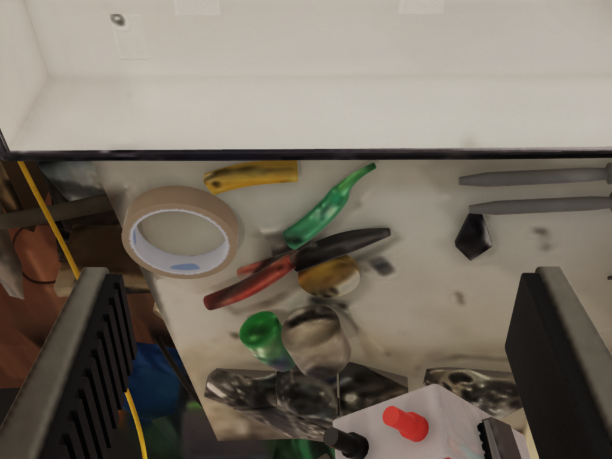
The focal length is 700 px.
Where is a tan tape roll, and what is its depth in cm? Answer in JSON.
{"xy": [167, 199], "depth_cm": 51.3}
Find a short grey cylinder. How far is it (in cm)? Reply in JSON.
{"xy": [306, 339], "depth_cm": 60.7}
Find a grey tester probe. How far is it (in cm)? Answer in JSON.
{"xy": [511, 205], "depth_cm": 52.5}
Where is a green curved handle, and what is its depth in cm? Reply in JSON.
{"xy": [302, 227], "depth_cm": 53.5}
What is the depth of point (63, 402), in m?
0.106
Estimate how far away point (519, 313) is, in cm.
13.2
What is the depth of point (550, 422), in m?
0.116
